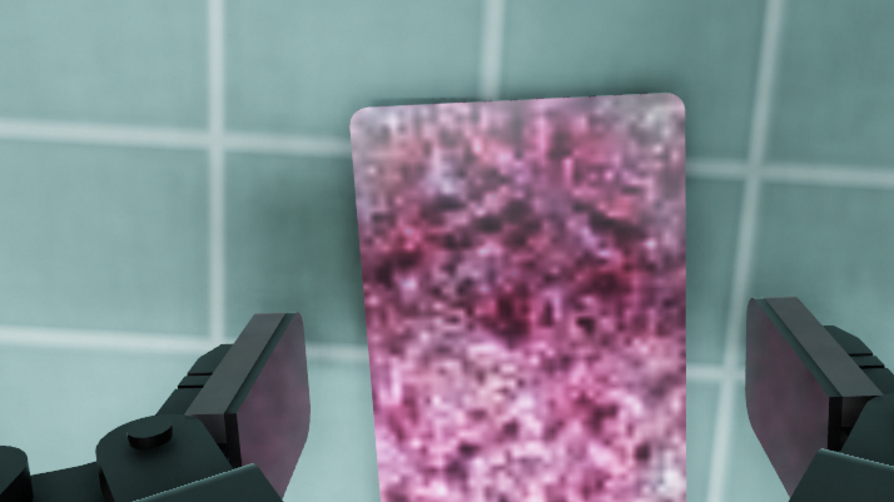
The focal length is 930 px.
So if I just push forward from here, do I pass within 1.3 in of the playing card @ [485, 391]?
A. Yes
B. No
A
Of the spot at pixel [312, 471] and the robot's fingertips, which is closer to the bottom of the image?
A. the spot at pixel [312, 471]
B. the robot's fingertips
A
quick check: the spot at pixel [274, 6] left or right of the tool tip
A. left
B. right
A
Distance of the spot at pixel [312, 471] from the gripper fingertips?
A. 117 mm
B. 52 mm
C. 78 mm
B
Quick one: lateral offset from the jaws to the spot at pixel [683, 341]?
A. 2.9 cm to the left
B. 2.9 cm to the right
B
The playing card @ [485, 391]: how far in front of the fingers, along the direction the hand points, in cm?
1.3 cm
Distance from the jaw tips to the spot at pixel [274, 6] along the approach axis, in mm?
15 mm
